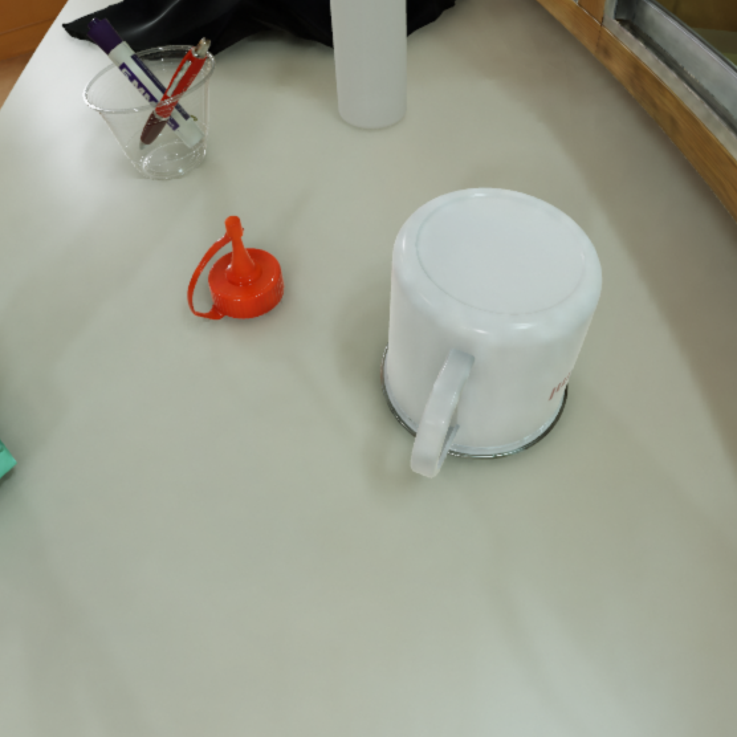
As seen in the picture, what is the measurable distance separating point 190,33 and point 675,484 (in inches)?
21.26

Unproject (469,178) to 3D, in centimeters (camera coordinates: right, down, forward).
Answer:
(7.1, -12.9, 40.2)

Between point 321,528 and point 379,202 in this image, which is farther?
point 379,202

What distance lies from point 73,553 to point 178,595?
5.7 centimetres

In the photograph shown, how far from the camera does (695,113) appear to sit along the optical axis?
276 mm

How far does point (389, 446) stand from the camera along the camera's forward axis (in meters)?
0.288

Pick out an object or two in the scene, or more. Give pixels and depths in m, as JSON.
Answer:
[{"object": "clear plastic cup", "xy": [151, 147], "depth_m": 0.376}, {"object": "white cup", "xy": [499, 286], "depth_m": 0.226}, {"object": "red cap", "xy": [233, 288], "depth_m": 0.325}]

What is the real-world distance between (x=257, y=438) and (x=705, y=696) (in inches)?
9.51

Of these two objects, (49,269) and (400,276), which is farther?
(49,269)

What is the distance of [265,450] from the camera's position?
0.287 m

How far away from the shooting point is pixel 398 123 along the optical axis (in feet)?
1.453

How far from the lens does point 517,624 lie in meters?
0.238

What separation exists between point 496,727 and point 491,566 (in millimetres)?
70

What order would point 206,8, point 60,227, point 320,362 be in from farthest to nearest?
point 206,8, point 60,227, point 320,362

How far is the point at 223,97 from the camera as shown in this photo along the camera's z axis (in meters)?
0.477

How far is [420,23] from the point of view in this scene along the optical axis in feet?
1.783

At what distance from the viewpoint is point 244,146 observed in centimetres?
43.1

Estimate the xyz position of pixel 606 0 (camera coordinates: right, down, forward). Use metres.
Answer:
(0.160, -0.232, 0.326)
